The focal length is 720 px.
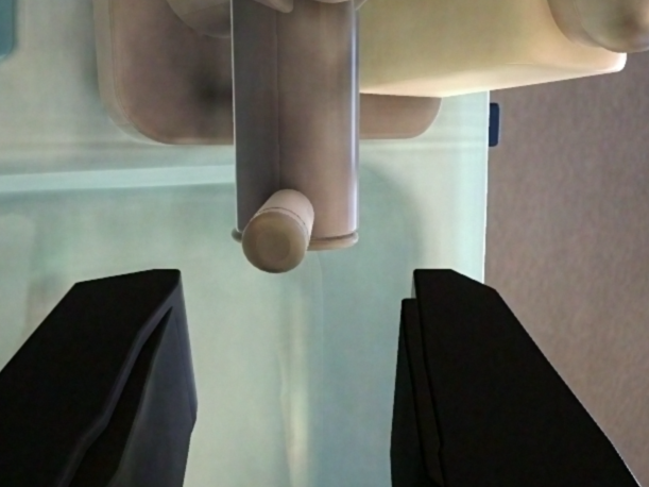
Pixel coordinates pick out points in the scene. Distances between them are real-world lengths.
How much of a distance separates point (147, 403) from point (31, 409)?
11 millimetres

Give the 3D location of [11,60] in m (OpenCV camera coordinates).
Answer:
(-0.062, -0.036, 0.143)

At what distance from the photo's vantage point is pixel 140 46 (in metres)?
0.14

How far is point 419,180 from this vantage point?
0.21m

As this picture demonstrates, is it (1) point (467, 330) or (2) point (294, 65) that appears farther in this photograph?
(2) point (294, 65)

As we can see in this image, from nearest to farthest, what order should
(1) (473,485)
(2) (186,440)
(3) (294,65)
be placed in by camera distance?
(1) (473,485), (2) (186,440), (3) (294,65)

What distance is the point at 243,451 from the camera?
25.2 cm

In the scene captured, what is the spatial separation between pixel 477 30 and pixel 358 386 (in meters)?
0.14

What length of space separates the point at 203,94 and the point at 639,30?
0.09 meters

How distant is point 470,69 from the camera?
0.14m

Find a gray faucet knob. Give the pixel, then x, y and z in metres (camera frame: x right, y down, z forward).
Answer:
[276,242], at (-0.006, 0.000, 0.093)

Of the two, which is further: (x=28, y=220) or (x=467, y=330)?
(x=28, y=220)

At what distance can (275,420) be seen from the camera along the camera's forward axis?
25.8 cm

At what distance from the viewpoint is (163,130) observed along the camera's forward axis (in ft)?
0.49

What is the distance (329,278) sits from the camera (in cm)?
24.8

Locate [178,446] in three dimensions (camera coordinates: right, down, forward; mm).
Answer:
(-18, 25, 89)

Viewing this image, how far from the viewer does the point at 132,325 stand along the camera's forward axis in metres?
0.08
